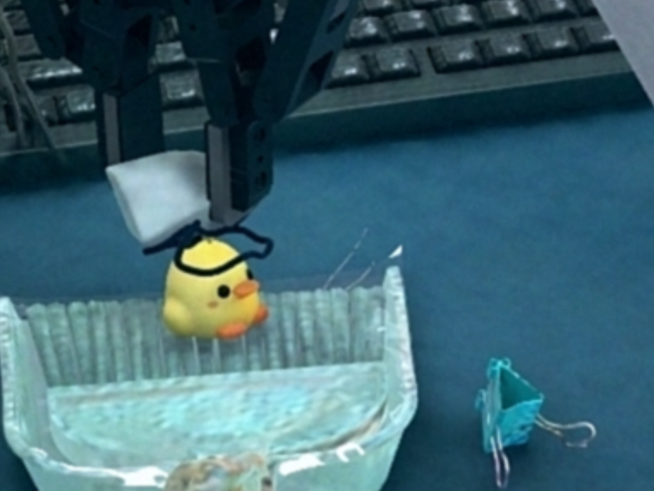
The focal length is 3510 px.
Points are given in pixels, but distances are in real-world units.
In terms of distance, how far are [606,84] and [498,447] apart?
0.741 ft

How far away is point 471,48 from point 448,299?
0.135m

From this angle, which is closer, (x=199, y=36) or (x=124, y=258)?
(x=199, y=36)

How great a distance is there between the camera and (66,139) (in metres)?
1.326

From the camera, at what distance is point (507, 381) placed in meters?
1.183

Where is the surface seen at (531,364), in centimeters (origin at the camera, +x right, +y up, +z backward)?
(7.2, -4.2, -123.5)

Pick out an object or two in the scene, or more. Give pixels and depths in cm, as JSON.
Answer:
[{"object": "light green dustpan", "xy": [273, 421], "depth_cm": 116.8}, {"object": "teal binder clip", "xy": [515, 421], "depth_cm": 118.2}]

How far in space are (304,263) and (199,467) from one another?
0.176m

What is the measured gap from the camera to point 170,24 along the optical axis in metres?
1.385

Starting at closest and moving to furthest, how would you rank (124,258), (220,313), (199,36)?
1. (199,36)
2. (220,313)
3. (124,258)

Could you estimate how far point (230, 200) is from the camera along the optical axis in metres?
1.121

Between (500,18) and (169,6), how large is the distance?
0.307 metres

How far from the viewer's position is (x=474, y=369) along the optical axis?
1.233m

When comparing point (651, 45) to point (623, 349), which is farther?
point (623, 349)

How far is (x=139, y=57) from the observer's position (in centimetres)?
113.0

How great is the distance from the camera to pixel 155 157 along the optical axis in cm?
112.6

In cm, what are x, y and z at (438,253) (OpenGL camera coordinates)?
(4.1, -0.3, -129.0)

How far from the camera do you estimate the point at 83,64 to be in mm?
1124
